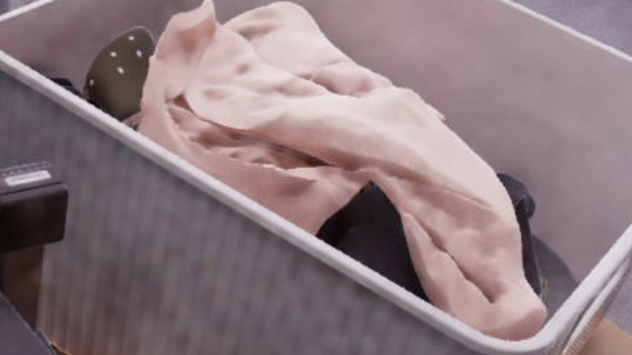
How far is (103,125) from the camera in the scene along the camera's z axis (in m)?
0.511

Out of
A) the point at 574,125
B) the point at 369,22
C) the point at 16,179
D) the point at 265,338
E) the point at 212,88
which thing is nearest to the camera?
the point at 16,179

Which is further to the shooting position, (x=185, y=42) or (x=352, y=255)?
(x=185, y=42)

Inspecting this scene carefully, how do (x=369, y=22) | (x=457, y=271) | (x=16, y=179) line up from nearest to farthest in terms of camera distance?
(x=16, y=179)
(x=457, y=271)
(x=369, y=22)

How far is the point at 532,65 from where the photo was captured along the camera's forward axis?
2.315ft

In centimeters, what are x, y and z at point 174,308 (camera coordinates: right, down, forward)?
(-6.5, 6.0, 54.2)

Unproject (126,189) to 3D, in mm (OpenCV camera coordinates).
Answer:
(-84, 5, 526)

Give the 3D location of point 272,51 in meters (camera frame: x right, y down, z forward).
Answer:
(-0.023, -0.068, 0.641)

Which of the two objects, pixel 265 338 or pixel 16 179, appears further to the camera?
pixel 265 338

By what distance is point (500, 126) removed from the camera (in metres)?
0.731

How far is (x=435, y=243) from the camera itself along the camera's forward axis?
1.850 ft

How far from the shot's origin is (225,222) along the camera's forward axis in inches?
19.72

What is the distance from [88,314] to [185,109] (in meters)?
0.113

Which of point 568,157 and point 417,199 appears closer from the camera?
point 417,199

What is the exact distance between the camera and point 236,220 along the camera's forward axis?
497mm

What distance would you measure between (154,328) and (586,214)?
0.970 feet

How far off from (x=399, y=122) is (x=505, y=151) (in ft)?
0.581

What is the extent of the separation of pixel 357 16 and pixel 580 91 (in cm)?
15.1

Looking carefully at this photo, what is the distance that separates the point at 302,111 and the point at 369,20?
20.3 cm

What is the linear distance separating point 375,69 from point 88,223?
10.76 inches

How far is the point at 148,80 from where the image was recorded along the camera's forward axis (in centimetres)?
59.5

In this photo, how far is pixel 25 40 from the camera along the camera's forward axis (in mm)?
712

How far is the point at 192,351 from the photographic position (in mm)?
548
